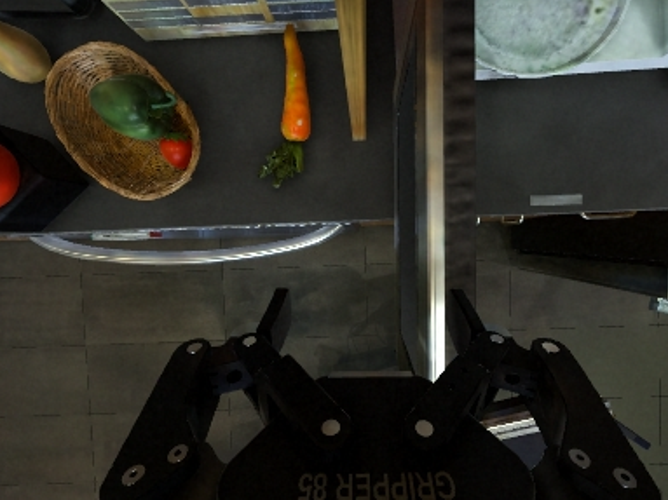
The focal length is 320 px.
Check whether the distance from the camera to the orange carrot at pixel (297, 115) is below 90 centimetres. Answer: yes
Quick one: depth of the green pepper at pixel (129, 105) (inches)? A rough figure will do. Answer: 16 inches
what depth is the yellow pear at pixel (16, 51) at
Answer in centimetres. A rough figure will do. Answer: 46 centimetres
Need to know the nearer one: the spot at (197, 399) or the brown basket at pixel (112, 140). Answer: the spot at (197, 399)
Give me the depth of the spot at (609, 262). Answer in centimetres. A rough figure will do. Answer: 74 centimetres
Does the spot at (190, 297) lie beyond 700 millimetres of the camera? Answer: yes
